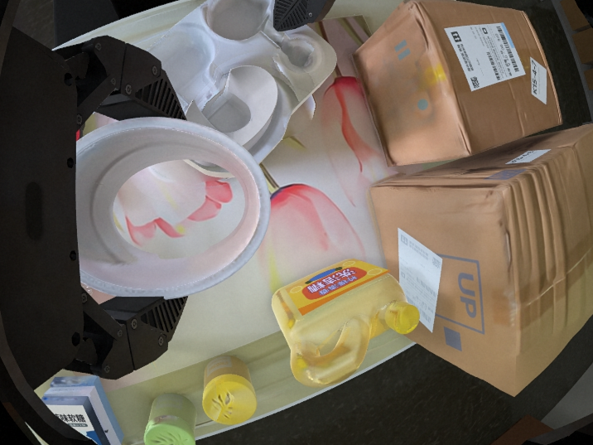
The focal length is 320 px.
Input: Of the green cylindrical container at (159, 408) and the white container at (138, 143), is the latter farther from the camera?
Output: no
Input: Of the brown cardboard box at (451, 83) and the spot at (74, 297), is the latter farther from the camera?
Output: no
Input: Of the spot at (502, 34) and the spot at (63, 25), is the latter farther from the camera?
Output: yes
